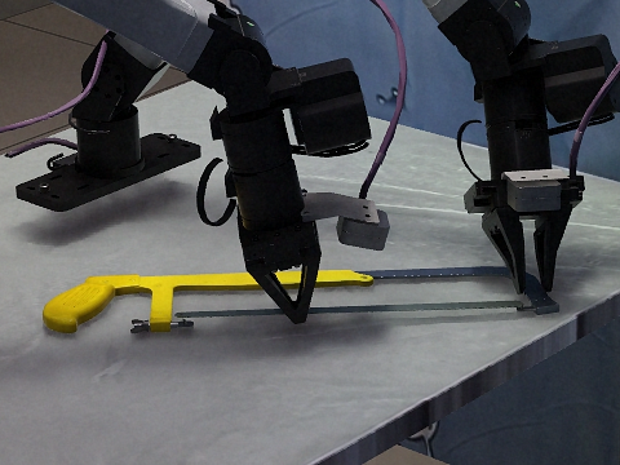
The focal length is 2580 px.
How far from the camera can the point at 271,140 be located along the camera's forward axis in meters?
2.226

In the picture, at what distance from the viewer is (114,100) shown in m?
2.493

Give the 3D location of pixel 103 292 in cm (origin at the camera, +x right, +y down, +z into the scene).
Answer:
(-18.9, 5.5, 236.5)

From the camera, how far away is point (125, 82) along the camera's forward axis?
2487mm

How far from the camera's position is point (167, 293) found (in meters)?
2.373

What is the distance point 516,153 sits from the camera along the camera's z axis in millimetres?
2367

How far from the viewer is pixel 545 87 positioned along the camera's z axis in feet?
7.757

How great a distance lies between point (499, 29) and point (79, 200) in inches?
17.75

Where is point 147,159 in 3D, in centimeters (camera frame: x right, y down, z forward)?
(-16.3, -7.3, 258.5)

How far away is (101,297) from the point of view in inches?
92.74

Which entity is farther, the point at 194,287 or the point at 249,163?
the point at 194,287

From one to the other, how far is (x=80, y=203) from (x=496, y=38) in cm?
44.7

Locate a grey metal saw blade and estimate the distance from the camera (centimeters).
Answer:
[314, 311], 231.6 centimeters

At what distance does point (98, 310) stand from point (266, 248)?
7.85 inches

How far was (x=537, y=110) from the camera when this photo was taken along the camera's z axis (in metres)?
2.382

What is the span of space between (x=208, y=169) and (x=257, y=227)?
0.225 ft

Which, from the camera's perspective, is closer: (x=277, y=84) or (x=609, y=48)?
(x=277, y=84)
